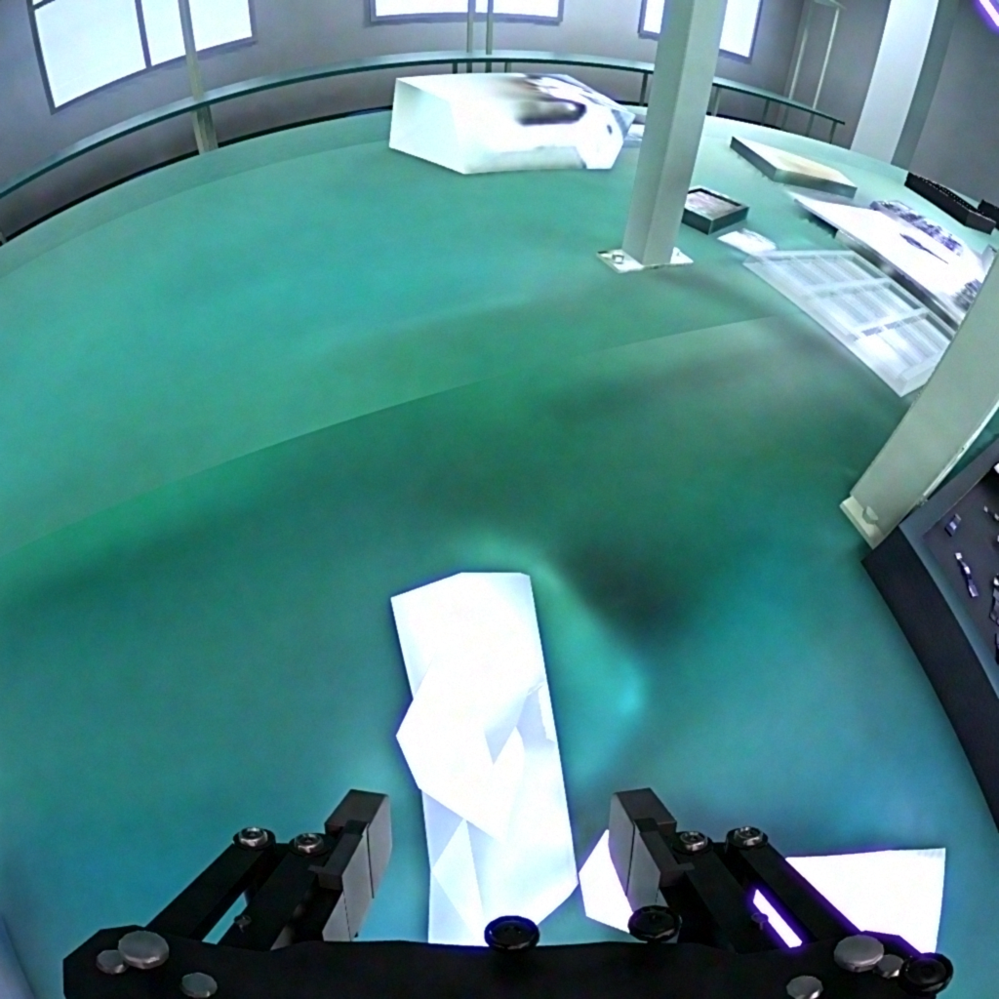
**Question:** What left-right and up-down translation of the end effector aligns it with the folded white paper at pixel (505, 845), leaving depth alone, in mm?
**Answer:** Depth aside, aligning with the folded white paper at pixel (505, 845) needs a move of 2 mm to the right and 47 mm down.

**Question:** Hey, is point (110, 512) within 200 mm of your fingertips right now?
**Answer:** nope

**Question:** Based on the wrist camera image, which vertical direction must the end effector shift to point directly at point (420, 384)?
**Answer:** Aiming the end effector at point (420, 384) requires, in the camera image, a move up.

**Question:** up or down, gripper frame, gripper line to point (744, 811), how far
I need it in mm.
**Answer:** In the wrist view, the vertical jog that puts the tool tip in line with point (744, 811) is 49 mm down.

